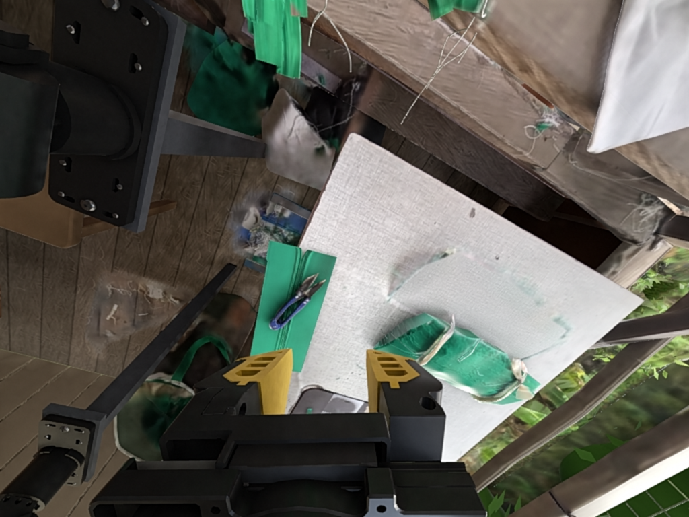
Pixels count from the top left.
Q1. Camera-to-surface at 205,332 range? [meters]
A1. ~0.880m.

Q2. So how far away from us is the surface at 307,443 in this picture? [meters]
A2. ~0.065m.

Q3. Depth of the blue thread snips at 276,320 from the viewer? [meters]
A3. ~0.315m.

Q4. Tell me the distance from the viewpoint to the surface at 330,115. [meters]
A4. ~0.617m.

